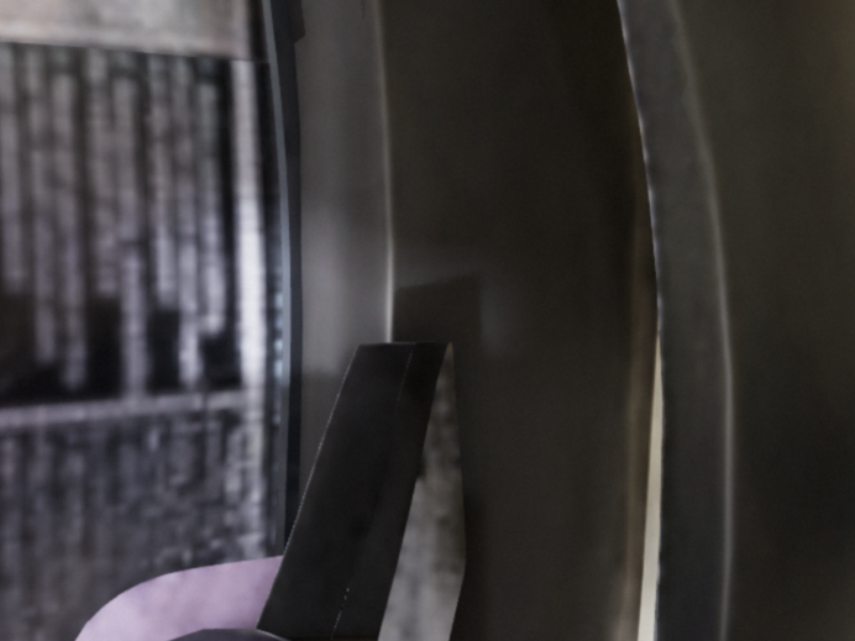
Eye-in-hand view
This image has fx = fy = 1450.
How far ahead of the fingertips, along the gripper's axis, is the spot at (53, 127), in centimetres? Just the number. 1.3
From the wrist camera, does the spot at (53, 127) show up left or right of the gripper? left
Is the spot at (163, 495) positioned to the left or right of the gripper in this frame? left
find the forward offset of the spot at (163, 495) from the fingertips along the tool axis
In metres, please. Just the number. 0.005
